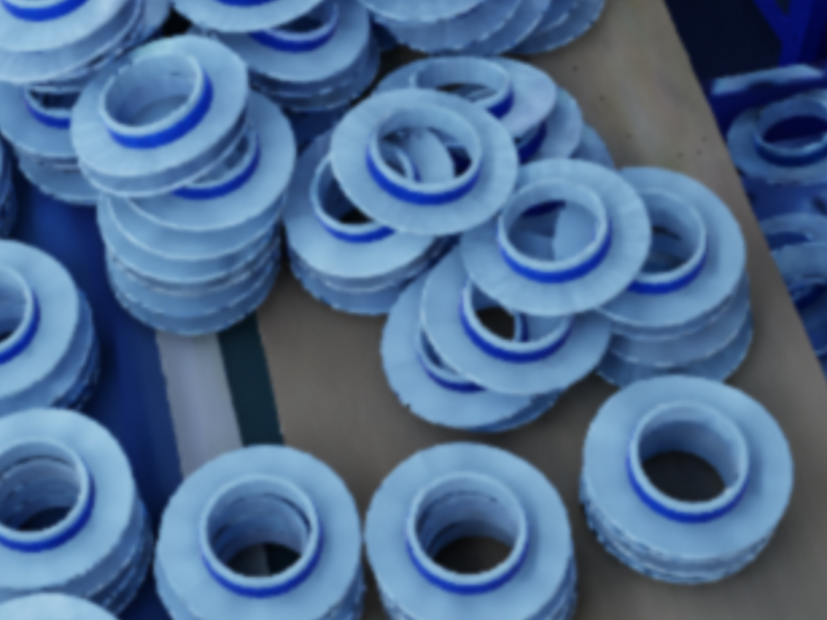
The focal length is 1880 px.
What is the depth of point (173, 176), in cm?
133.1
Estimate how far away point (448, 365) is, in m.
1.359
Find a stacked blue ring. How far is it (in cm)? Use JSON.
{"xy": [769, 465], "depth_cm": 124.3}
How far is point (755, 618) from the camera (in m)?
1.257
